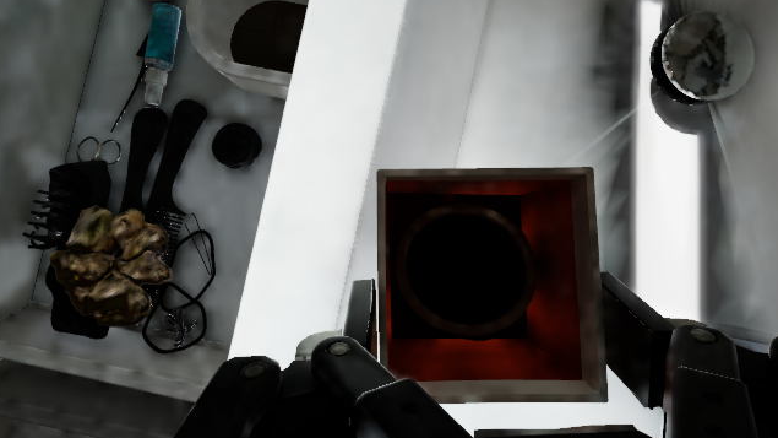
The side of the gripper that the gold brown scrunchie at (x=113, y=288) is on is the left.
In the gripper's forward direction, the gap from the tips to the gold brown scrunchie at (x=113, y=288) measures 0.275 m.
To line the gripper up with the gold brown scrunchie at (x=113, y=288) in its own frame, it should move 0.275 m to the left and 0.130 m down.
